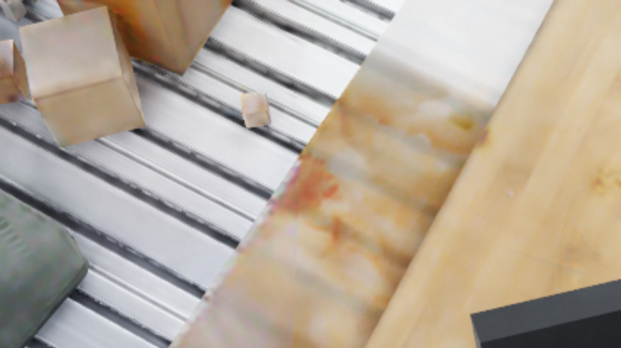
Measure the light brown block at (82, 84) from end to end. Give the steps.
True size ~ 8.1 cm
Endpoints: (65, 16), (96, 138)
Size in pixels = sqrt((96 - 65)**2 + (138 - 16)**2) = 126 px
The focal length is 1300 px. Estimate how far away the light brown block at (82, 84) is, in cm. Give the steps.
Distance from the camera = focal length * true size / size in pixels = 1300 * 8.1 / 126 = 83.6 cm
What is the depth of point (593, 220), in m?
0.814
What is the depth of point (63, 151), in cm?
88.0
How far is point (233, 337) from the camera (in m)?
0.804
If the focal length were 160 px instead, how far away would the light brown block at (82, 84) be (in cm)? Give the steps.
Distance from the camera = focal length * true size / size in pixels = 160 * 8.1 / 126 = 10.3 cm
